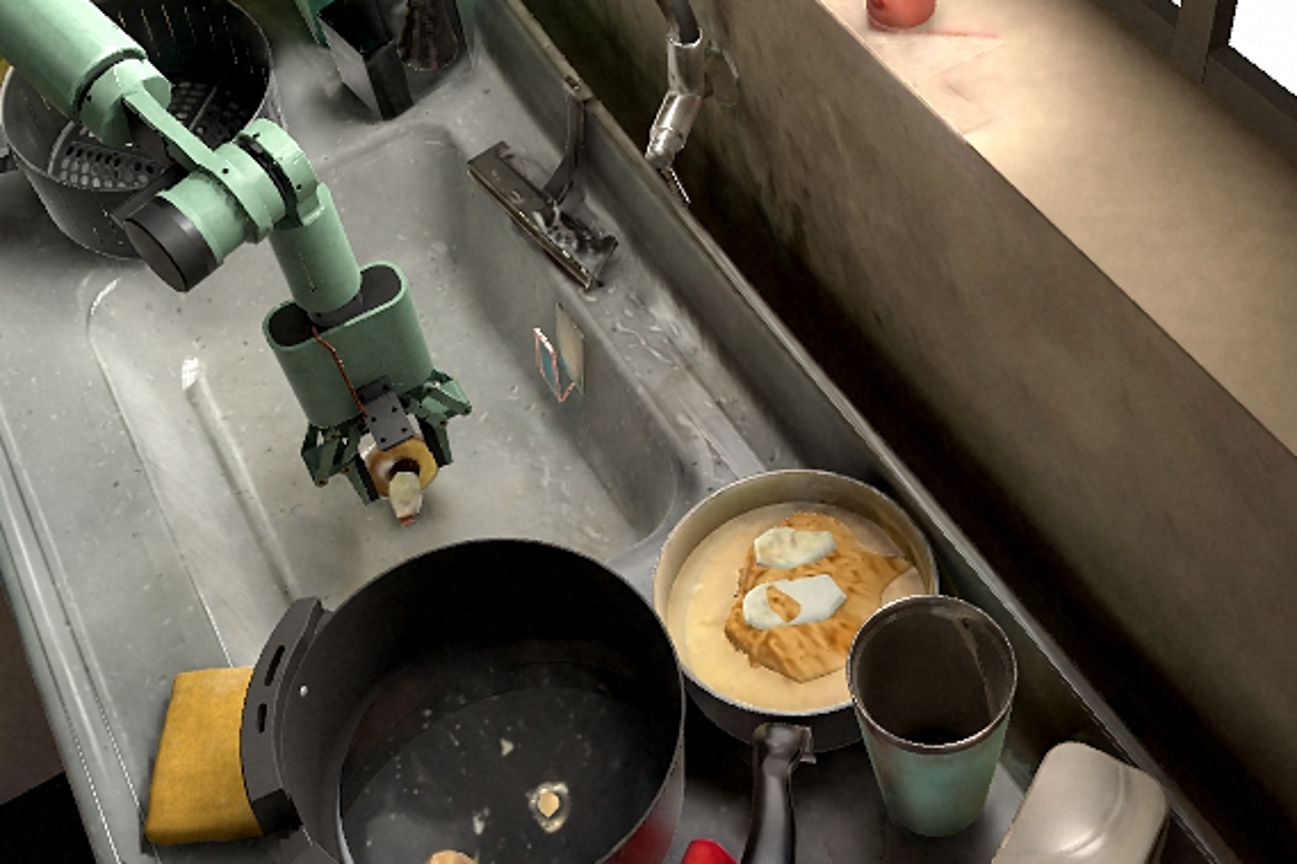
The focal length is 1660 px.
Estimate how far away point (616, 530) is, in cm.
124.8
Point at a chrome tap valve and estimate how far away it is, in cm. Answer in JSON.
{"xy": [680, 108], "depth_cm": 115.5}
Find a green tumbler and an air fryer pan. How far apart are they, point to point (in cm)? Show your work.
Green tumbler: pixel (949, 714), depth ≈ 97.9 cm
Air fryer pan: pixel (374, 703), depth ≈ 104.7 cm
Gap across the image ≈ 35.0 cm
Depth gap = 104.7 − 97.9 = 6.8 cm
Total distance = √(gap across the image² + depth gap²) = √(35.0² + 6.8²) = 35.7 cm
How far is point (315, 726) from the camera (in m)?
0.99
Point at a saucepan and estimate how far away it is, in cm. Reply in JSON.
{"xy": [744, 698], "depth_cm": 99.3}
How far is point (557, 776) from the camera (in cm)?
100.1
